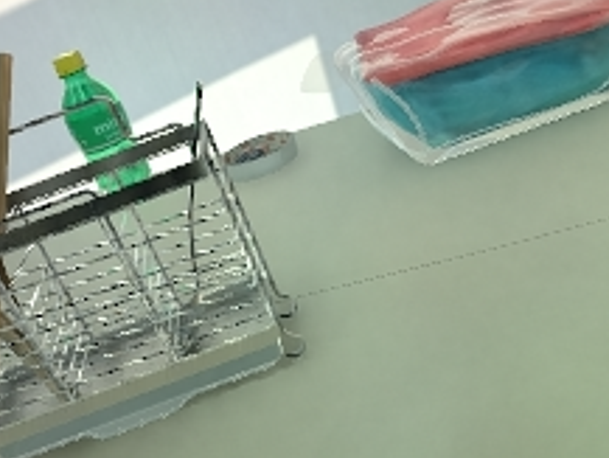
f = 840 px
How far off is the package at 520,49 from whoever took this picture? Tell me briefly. Depth: 0.687 m.
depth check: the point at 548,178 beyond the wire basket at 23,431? Yep.
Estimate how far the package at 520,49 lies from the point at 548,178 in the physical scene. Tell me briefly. Just about 0.118 m.
